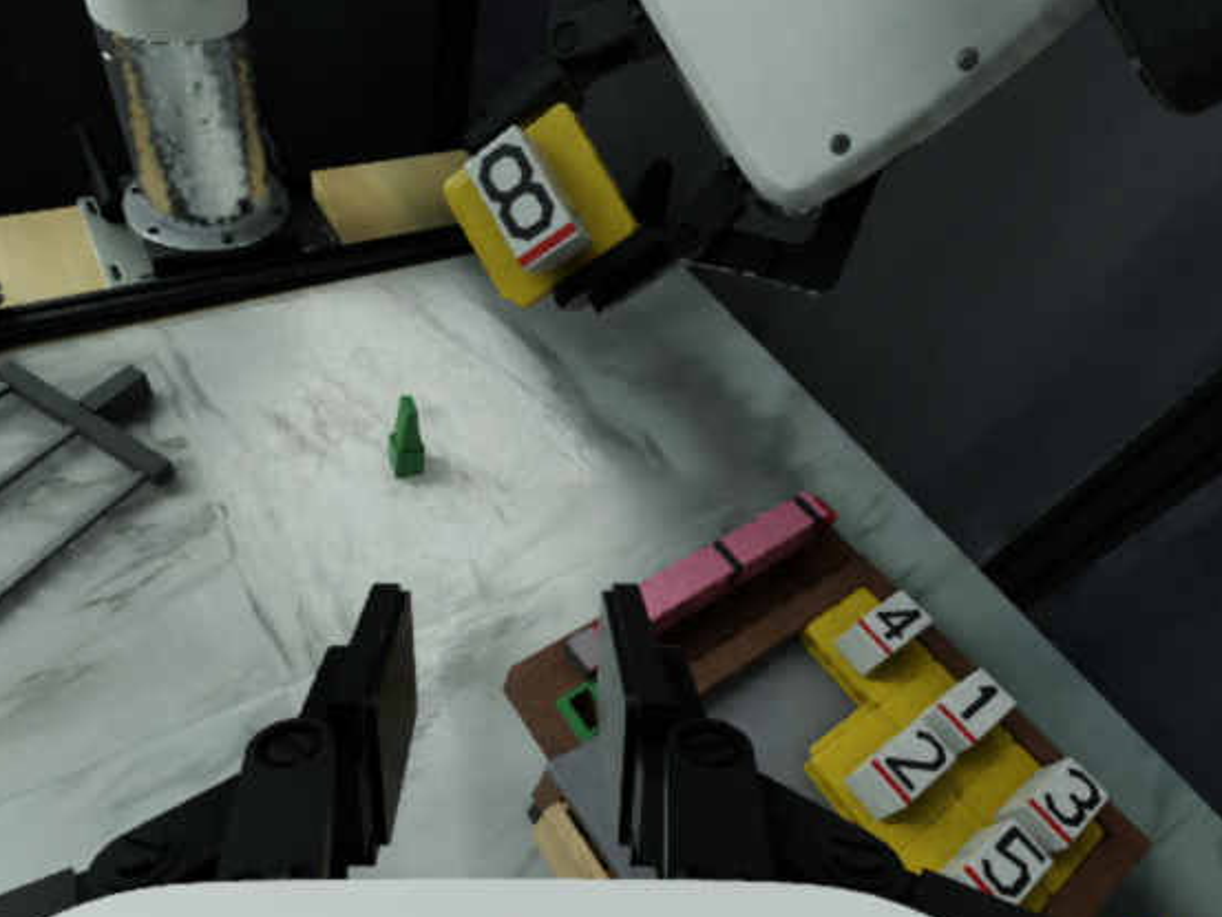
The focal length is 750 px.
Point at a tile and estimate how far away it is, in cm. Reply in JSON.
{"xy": [522, 224], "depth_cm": 23.0}
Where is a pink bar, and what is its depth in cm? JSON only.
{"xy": [681, 582], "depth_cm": 35.5}
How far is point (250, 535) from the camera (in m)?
0.466
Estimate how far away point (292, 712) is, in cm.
40.5
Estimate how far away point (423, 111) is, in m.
0.839
